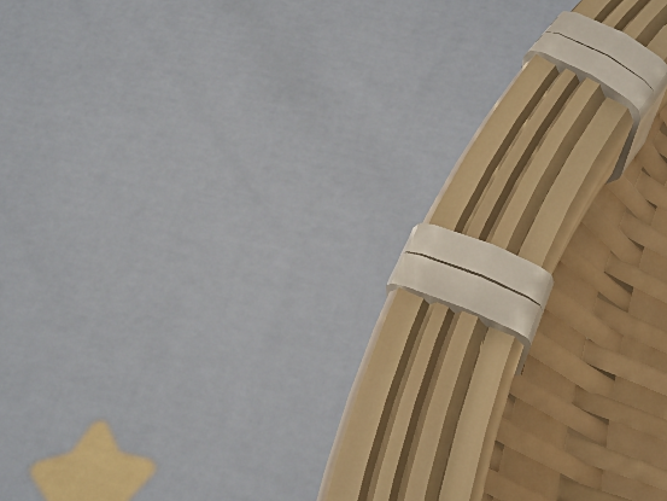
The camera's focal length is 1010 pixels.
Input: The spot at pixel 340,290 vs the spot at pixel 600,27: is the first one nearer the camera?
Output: no
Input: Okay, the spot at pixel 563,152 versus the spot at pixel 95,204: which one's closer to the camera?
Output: It's the spot at pixel 563,152.
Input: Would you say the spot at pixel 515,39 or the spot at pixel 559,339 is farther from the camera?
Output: the spot at pixel 515,39
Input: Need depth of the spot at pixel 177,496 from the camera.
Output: Somewhere near 27.9 cm.
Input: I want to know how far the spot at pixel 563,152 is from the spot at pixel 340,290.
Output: Close to 22.0 cm.
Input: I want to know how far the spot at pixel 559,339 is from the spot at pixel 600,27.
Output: Looks like 4.1 cm.
